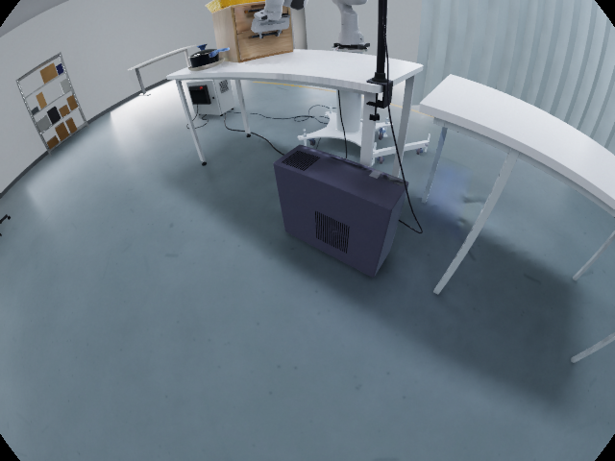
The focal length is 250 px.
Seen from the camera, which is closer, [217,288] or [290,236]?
[217,288]

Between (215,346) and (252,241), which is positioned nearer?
(215,346)

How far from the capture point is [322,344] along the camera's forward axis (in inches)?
35.40

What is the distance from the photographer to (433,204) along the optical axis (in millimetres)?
1373

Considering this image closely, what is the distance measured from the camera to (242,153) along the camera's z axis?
1.871 m

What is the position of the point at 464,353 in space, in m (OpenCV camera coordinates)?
(0.630, 0.495, 0.799)

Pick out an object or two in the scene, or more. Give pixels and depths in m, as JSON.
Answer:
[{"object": "side table", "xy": [494, 119], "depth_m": 0.514}, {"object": "control box", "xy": [220, 100], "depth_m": 2.355}, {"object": "pan", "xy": [209, 60], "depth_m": 1.071}, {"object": "computer", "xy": [371, 210], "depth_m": 0.820}]

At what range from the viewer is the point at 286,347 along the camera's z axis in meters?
0.898

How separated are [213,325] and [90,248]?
3.873 ft

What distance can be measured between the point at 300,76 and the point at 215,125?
1.880 meters

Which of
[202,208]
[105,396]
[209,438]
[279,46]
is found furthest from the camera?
[202,208]

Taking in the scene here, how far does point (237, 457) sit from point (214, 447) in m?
0.092

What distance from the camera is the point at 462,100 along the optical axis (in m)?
0.600

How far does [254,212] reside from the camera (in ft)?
4.610

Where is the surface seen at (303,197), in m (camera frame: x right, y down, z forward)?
(-0.017, -0.131, 1.001)

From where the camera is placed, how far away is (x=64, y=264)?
1.210 m

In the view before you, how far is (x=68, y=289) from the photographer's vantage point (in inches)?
42.30

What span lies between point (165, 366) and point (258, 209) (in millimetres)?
948
